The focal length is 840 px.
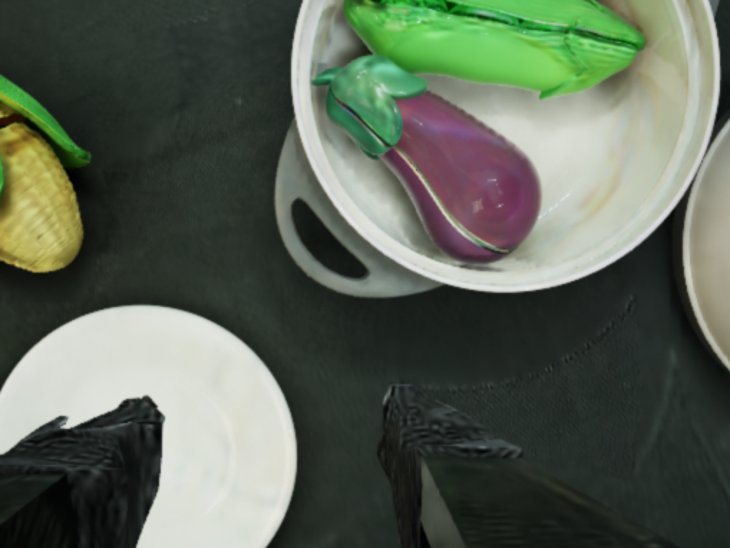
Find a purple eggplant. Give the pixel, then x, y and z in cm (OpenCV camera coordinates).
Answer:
(496, 187), at (3.8, -2.5, 24.2)

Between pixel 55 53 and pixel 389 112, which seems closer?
pixel 389 112

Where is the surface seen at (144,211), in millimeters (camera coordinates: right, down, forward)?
(-73, -21, 277)

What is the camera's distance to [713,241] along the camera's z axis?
0.26 m

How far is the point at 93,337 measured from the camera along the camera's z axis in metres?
0.27

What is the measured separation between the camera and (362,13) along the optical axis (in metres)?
0.25

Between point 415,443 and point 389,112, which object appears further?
point 389,112

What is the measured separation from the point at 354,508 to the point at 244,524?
3.8 cm

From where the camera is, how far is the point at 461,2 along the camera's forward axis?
250 millimetres

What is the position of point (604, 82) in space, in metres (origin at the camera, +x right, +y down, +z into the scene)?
(0.080, -0.064, 0.279)

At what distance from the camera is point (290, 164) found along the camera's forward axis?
23.0cm

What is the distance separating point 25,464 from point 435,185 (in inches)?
6.80

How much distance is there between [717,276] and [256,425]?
0.15m

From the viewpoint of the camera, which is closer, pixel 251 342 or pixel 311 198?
pixel 311 198

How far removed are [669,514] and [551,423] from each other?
0.05 metres

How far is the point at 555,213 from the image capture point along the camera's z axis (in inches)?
11.04

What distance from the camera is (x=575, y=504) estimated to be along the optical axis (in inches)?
3.10

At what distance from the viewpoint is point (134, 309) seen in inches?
10.53
